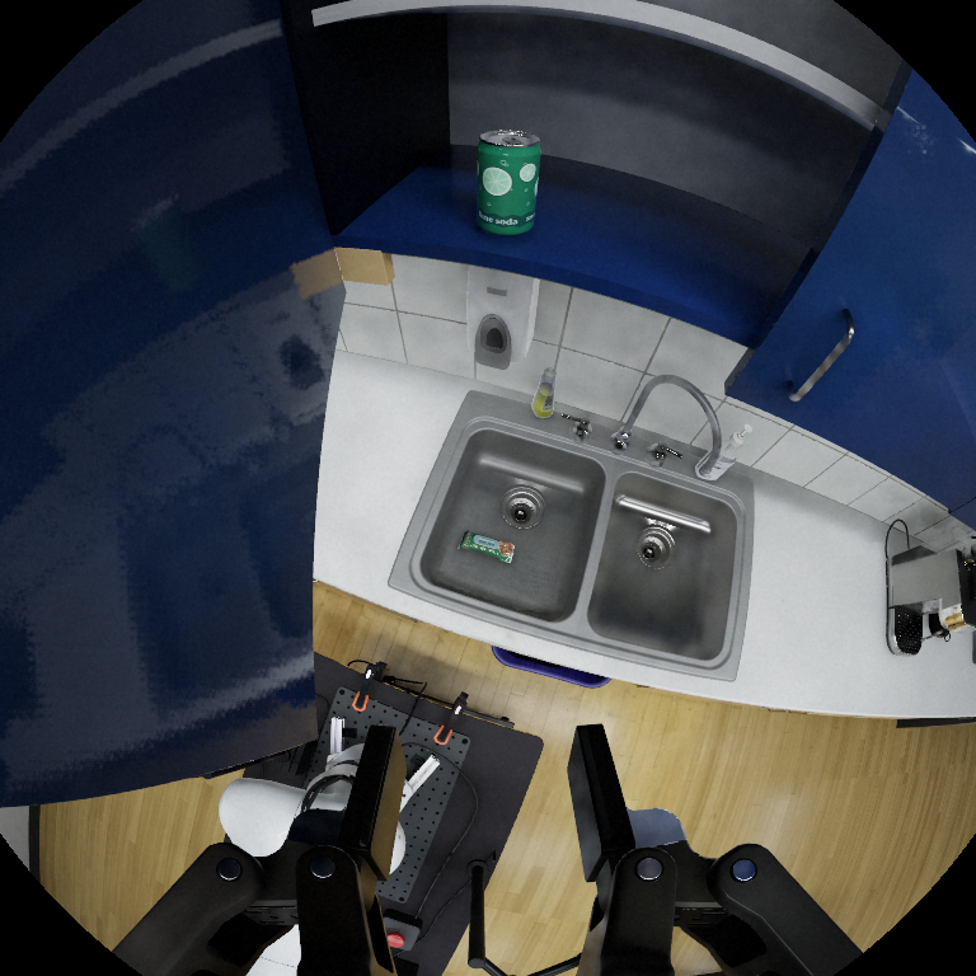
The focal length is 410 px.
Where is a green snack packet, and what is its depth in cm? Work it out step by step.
Position in the image: (497, 548)
Edges: (462, 538), (513, 553)
Apparent size = √((513 - 462)² + (553 - 538)²) = 53 px
Real size ≈ 13.0 cm
Distance from the camera = focal length × real size / apparent size = 410 × 13.0 / 53 = 100.6 cm
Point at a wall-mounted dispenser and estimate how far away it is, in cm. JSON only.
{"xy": [494, 356], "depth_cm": 82.3}
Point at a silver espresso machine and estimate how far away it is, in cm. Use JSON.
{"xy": [938, 575], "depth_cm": 61.9}
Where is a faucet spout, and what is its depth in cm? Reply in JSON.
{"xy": [650, 385], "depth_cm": 77.8}
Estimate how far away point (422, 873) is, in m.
0.601
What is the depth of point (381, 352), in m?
1.094
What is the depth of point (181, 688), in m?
0.118
